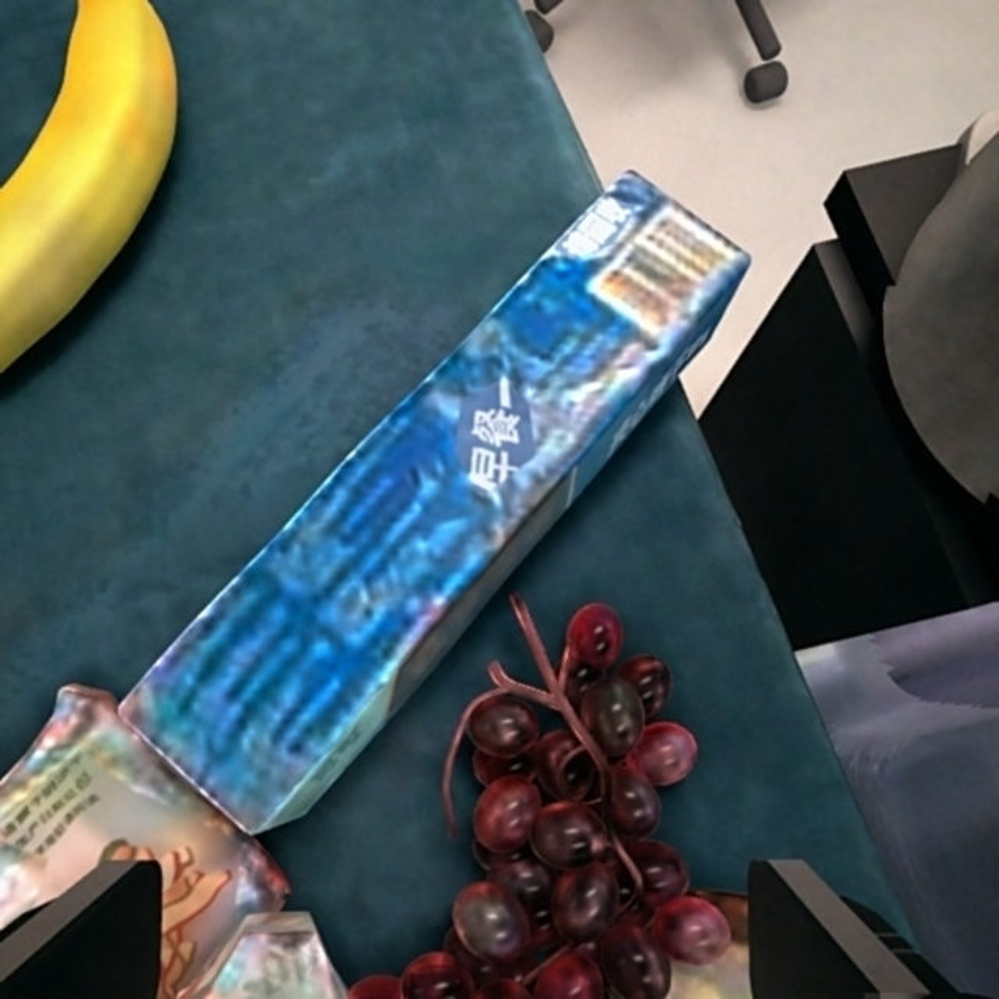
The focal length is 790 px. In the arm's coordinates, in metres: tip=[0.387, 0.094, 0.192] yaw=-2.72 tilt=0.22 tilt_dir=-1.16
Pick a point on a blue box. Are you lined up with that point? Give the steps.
Blue box: pixel (342, 671)
Going straight down, the gripper lands at: (474, 826)
Offset right in the image ≈ -0.032 m
Offset up in the image ≈ 0.038 m
Image right, in the arm's axes = (cos(yaw), sin(yaw)) = (cos(-2.72), sin(-2.72)) = (-0.912, -0.409)
Image up, in the arm's axes = (-sin(yaw), cos(yaw)) = (0.409, -0.912)
Move = offset right × image right + offset up × image up = -0.032 × (-0.912, -0.409) + 0.038 × (0.409, -0.912) = (0.045, -0.022) m
Target = tip + move = (0.387, 0.094) + (0.045, -0.022) = (0.432, 0.072) m
Length of the move = √(0.045² + (-0.022)²) = 0.050 m
Lined up (within 0.02 m)? 0.050 ≥ 0.02, so no
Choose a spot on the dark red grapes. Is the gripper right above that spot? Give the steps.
Dark red grapes: pixel (478, 959)
Going straight down, the gripper lands at: (474, 826)
Offset right in the image ≈ 0.001 m
Offset up in the image ≈ -0.034 m
Image right, in the arm's axes = (cos(yaw), sin(yaw)) = (cos(-2.72), sin(-2.72)) = (-0.912, -0.409)
Image up, in the arm's axes = (-sin(yaw), cos(yaw)) = (0.409, -0.912)
Move = offset right × image right + offset up × image up = 0.001 × (-0.912, -0.409) + (-0.034) × (0.409, -0.912) = (-0.015, 0.031) m
Target = tip + move = (0.387, 0.094) + (-0.015, 0.031) = (0.372, 0.125) m
Length of the move = √((-0.015)² + 0.031²) = 0.034 m
Lined up (within 0.02 m)? 0.034 ≥ 0.02, so no
